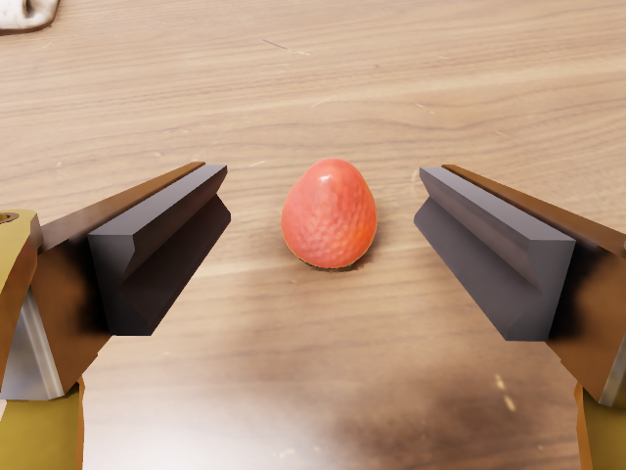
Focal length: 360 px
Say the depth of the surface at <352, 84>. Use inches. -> Depth: 8.9in.
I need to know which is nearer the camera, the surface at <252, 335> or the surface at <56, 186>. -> It looks like the surface at <252, 335> is nearer.
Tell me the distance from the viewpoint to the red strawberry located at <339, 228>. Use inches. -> Looks like 5.4in.
